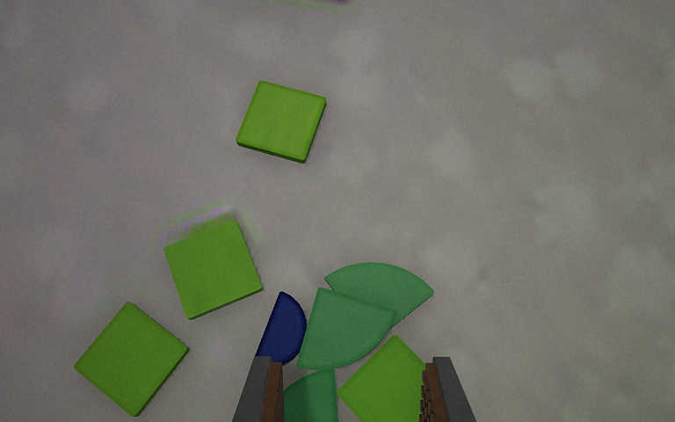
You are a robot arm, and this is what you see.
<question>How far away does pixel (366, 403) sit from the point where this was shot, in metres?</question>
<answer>The camera is 0.184 m from pixel (366, 403).</answer>
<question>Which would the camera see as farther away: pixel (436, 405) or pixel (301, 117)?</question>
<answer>Pixel (301, 117), it's more distant.</answer>
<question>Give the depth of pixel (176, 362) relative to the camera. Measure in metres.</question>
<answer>Pixel (176, 362) sits about 0.190 m away.</answer>
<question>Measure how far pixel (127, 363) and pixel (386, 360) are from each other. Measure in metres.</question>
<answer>Roughly 0.081 m.</answer>
